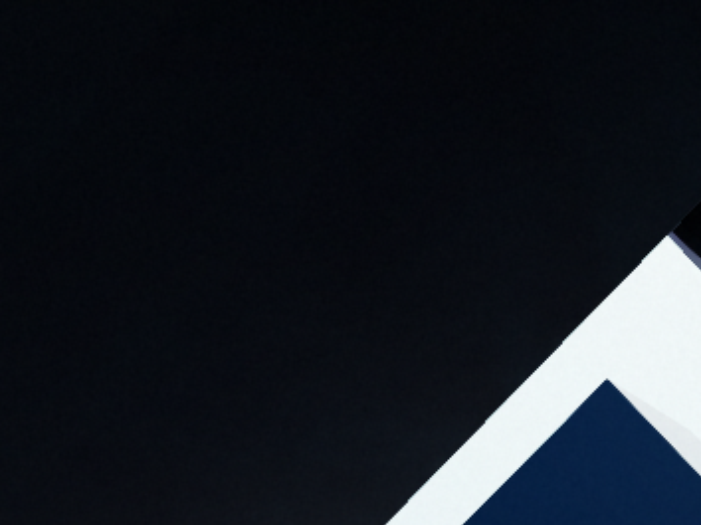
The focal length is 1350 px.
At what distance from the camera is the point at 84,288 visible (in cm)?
8.4

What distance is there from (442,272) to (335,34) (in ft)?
0.099

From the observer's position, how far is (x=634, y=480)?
167.7 cm

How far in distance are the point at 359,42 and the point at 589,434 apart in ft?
5.530

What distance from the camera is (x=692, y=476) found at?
64.63 inches

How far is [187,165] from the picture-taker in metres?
0.082

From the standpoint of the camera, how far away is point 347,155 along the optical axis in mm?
90

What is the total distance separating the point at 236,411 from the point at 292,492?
0.66 inches

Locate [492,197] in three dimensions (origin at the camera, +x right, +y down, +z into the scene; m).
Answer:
(0.011, -0.005, 0.104)

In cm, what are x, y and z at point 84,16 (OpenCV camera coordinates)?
(-1.3, -1.2, 7.0)

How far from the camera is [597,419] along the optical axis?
5.658 ft

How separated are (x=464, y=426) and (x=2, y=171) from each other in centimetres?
6.5

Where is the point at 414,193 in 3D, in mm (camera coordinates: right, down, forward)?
(5, -5, 97)

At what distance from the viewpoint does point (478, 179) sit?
0.332ft

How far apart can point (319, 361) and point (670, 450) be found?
1627 mm

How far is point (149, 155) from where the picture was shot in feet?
0.260

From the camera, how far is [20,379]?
3.38 inches

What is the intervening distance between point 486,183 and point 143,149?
32 mm
